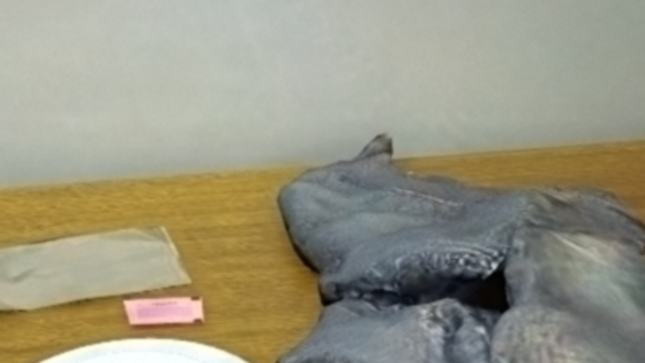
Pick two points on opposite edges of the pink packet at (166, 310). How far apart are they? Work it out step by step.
Physical span ≈ 5.3 cm
Opposite edges: (127, 312), (202, 309)
Apparent span = √((202 - 127)² + (312 - 309)²) = 75 px
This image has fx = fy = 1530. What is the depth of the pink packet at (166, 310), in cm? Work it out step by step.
Depth = focal length × physical span / apparent span = 1530 × 5.3 / 75 = 108.1 cm
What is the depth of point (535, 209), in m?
1.02
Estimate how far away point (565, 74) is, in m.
1.30
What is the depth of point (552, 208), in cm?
103.6
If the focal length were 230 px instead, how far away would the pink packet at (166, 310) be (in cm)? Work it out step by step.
Depth = focal length × physical span / apparent span = 230 × 5.3 / 75 = 16.3 cm
